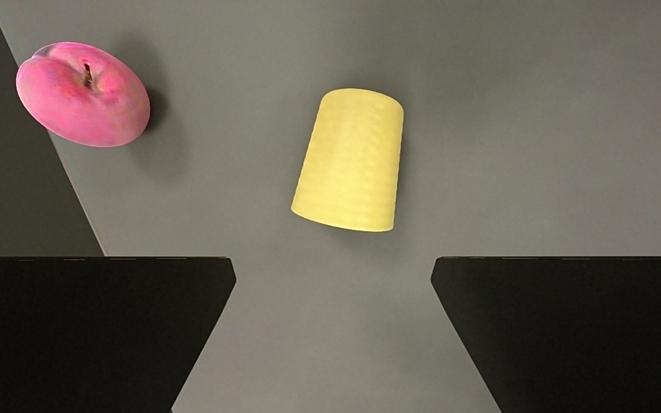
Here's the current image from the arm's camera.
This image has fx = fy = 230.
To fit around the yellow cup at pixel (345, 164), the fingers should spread 6.1 cm.
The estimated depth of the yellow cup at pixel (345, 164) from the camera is 13.3 cm.
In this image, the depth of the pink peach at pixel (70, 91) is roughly 16.1 cm.
